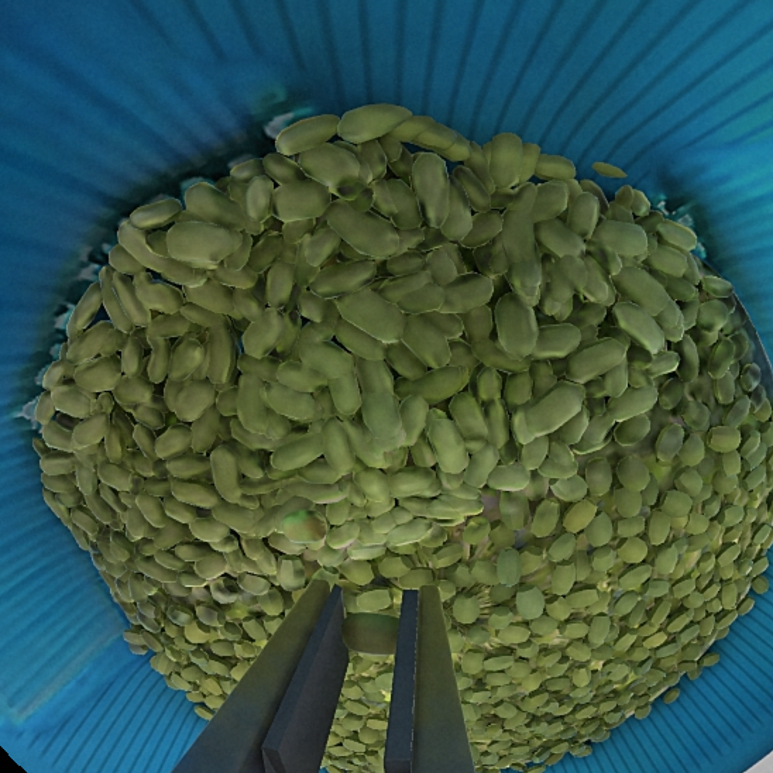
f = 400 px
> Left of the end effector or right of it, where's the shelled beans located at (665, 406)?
right
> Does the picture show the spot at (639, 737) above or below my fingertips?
below
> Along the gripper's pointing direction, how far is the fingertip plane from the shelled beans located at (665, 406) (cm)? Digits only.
5.1
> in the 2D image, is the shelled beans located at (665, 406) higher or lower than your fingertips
higher
